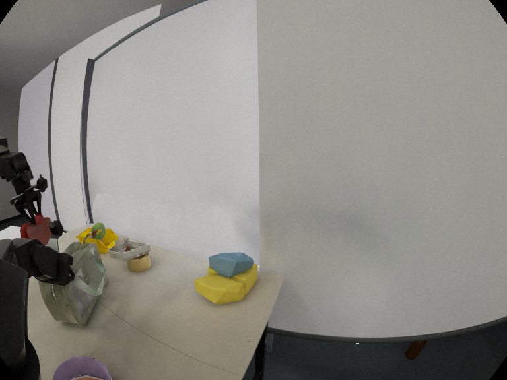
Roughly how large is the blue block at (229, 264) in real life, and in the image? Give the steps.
Real size ≈ 12.8 cm
Opposite edges: (209, 267), (253, 262)
Apparent size = √((253 − 209)² + (267 − 262)²) = 44 px
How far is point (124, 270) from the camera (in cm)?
62.6
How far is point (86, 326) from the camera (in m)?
0.34
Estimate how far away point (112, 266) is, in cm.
64.0
